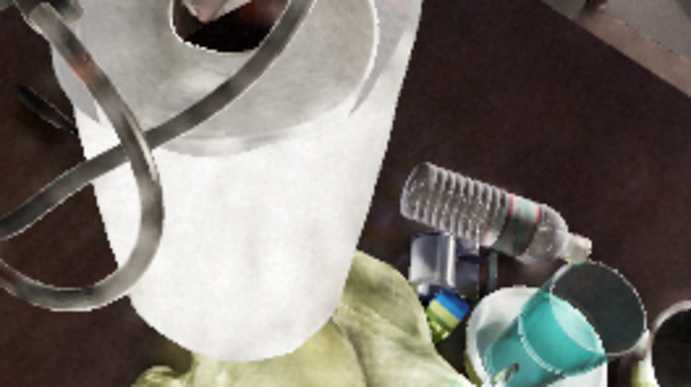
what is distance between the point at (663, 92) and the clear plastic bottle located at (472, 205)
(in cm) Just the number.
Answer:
38.6
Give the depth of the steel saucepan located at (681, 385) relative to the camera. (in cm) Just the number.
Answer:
102.6
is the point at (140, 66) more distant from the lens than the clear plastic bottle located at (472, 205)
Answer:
nope
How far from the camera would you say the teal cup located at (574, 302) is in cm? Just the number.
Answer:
91.7
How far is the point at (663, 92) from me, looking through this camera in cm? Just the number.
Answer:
123.6
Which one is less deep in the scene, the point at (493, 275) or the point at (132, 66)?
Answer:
point at (132, 66)
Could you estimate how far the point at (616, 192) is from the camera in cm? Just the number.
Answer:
113.5
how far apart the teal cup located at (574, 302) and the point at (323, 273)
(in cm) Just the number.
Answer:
48.5
